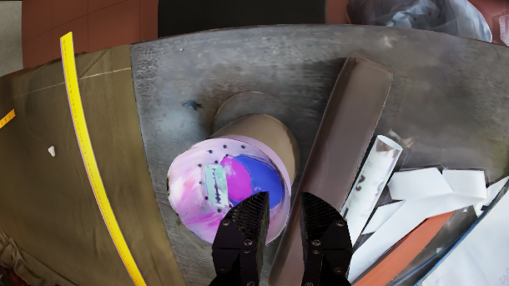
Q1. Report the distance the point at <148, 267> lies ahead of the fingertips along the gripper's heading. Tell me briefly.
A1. Around 0.147 metres forward.

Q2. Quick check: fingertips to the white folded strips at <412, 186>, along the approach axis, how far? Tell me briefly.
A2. About 0.057 metres along the axis.

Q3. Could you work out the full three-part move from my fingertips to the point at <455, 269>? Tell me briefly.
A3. Travel 0.215 metres right, 0.128 metres down and 0.040 metres forward.

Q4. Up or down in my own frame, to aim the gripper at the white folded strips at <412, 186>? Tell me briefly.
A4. It's down.

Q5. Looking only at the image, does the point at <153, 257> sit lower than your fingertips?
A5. Yes.

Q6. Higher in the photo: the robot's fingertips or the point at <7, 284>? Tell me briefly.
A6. The robot's fingertips are higher in the photo.

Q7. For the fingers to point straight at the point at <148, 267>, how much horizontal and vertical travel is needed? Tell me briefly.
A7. Correction is 0.251 metres left and 0.223 metres down.

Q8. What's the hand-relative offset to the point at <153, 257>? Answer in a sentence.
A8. The fingertips need to go 0.230 metres left, 0.193 metres down and 0.142 metres forward.

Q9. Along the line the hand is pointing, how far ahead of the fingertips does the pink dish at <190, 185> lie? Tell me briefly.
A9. 0.036 metres from the fingertips.

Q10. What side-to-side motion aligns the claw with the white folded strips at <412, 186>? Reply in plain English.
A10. 0.131 metres right to line up with the white folded strips at <412, 186>.

